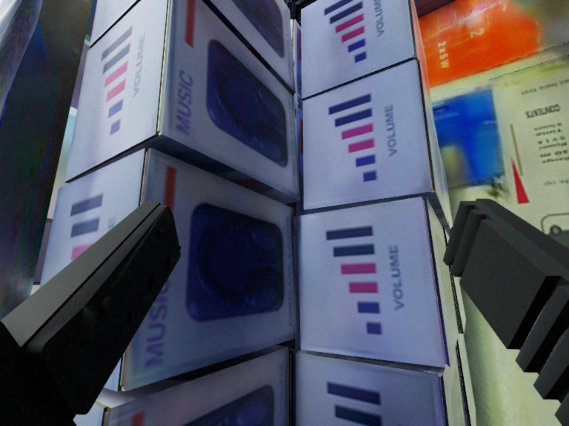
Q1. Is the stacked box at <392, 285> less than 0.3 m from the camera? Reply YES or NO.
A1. YES

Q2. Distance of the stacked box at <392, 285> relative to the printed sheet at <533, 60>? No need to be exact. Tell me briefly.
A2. Just about 0.40 m.

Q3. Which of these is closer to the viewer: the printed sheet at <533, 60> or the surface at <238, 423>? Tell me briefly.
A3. The surface at <238, 423> is nearer.

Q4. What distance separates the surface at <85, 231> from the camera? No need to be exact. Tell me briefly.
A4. Approximately 0.14 m.

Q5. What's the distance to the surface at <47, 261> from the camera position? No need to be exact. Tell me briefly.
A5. About 0.16 m from the camera.

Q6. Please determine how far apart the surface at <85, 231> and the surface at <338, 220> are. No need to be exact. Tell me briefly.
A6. About 0.15 m apart.

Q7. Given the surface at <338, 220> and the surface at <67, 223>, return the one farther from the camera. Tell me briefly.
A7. The surface at <338, 220>, I'd say.

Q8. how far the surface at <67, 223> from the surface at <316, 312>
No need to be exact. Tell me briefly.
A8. Just about 0.16 m.

